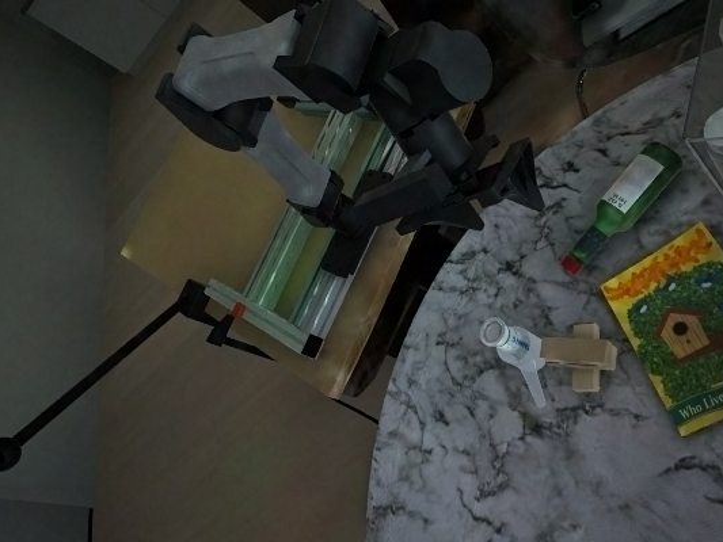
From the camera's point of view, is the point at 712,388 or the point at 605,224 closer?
the point at 712,388

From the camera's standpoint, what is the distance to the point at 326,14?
1.613 feet

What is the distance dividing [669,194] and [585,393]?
255 mm

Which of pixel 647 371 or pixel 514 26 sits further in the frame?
pixel 514 26

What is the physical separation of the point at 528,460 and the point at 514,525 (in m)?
0.074

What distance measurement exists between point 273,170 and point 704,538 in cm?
65.9

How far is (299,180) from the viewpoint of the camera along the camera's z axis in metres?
0.854

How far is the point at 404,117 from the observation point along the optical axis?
530 mm

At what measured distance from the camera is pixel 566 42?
4.157 ft

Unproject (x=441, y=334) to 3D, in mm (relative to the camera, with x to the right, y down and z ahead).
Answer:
(115, 90, 845)

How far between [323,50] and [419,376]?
50.2 centimetres

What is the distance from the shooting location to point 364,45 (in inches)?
19.68

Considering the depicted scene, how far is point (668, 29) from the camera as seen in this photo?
111.3cm

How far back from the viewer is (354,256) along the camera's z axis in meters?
1.016

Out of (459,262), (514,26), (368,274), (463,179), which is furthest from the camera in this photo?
(514,26)

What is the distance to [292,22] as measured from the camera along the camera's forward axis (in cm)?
52.2

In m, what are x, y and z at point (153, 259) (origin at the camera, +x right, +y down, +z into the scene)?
(-0.582, -0.032, 1.694)
